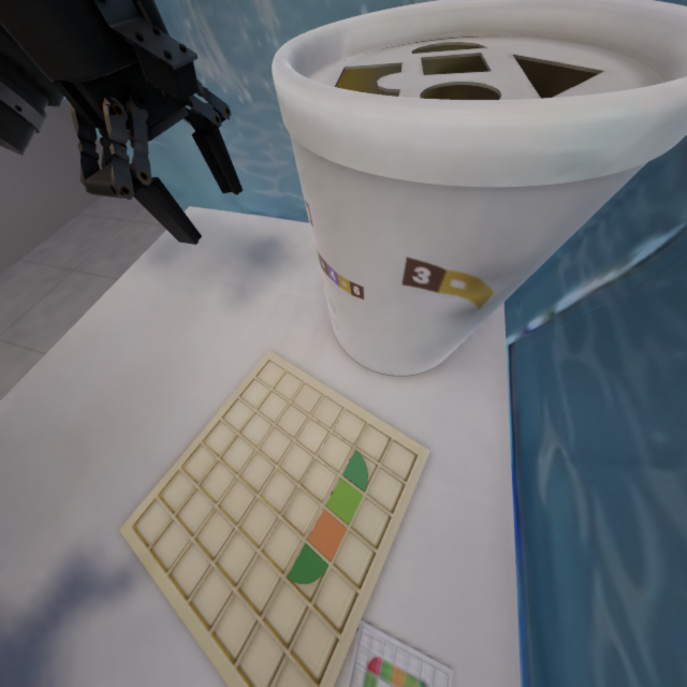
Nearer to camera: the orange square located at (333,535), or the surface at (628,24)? the surface at (628,24)
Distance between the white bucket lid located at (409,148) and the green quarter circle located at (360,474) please 9.3 in
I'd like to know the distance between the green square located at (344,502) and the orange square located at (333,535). 1.0 in
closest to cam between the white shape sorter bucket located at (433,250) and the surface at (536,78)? the white shape sorter bucket located at (433,250)
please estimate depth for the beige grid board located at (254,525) 7.5 in
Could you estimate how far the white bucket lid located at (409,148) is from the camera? 2.4 in
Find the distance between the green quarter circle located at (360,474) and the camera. 7.9 in
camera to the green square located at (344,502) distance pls 7.5 in
